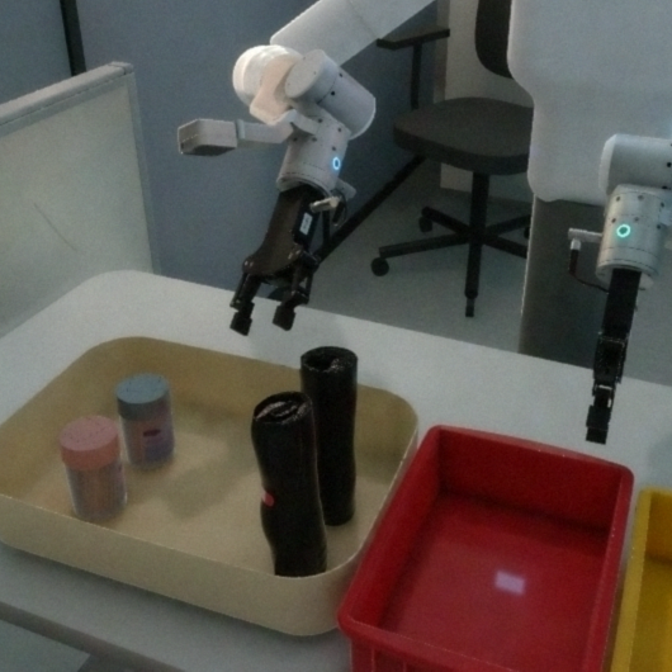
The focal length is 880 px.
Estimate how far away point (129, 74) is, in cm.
120.7
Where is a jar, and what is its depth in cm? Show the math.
Position in the image: (96, 497)
Edges: (71, 494), (125, 482)
Size in the image = √((125 − 71)² + (494 − 482)²) = 55 px
Actual size ≈ 4.6 cm
Depth = focal length × actual size ÷ size in the image = 880 × 4.6 ÷ 55 = 73.6 cm
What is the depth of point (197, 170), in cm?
207.6
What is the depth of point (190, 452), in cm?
87.0
